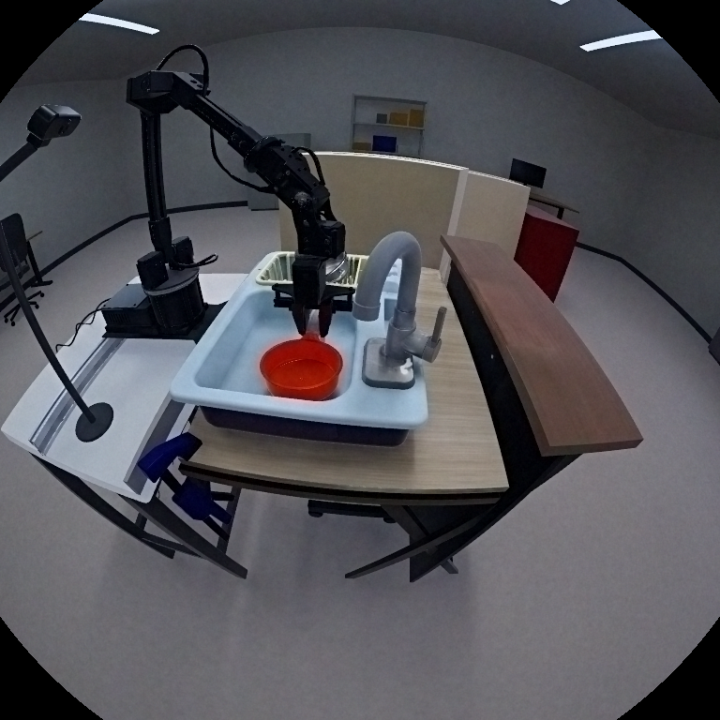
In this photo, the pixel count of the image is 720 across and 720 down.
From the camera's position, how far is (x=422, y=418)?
27.1cm

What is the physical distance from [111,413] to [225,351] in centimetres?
21.3

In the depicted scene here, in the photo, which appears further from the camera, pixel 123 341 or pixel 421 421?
pixel 123 341

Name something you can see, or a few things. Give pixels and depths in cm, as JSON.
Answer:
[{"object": "yellow dish rack", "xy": [261, 277], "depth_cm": 46.2}]

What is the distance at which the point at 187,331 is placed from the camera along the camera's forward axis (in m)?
0.43

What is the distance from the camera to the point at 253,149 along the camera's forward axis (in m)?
0.24

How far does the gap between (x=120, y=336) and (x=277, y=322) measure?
29.8cm

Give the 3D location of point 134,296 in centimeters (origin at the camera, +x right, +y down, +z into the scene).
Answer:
(-39.1, -11.0, 42.0)

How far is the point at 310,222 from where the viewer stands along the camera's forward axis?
11.05 inches

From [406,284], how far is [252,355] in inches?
9.69

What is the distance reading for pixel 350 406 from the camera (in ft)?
0.91

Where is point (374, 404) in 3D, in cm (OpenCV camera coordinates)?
(1.3, 4.1, 28.1)

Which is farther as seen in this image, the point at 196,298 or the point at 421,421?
the point at 196,298

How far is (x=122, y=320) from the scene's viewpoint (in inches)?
16.07

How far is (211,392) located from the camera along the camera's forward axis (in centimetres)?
27.8

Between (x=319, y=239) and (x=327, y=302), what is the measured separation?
0.277 ft

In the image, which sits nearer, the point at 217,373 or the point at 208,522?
the point at 217,373

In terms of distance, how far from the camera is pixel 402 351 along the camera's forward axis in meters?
0.31
